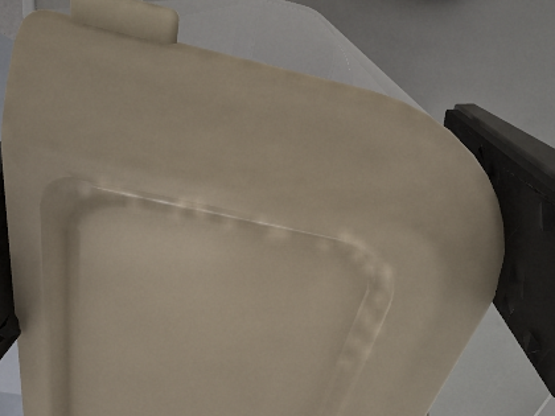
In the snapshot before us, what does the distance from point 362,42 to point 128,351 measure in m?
0.317

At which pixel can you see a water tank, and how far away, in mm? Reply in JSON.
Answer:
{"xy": [274, 293], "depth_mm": 63}

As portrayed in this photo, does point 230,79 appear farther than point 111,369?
No

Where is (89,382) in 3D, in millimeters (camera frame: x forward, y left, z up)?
(73, 31, -29)

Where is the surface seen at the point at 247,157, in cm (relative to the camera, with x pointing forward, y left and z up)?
(5.1, 0.3, 0.6)

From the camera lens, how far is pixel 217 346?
2.68 inches

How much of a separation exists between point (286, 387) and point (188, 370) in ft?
0.054

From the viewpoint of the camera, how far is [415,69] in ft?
1.119

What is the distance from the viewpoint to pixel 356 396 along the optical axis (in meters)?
0.068

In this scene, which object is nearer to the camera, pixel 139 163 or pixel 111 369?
pixel 139 163

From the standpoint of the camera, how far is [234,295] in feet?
0.207

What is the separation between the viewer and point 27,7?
32.6 centimetres

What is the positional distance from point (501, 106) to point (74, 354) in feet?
1.227

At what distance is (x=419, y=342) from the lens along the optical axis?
6.3 centimetres

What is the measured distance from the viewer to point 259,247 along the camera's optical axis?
59mm

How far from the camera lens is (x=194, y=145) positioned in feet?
0.165
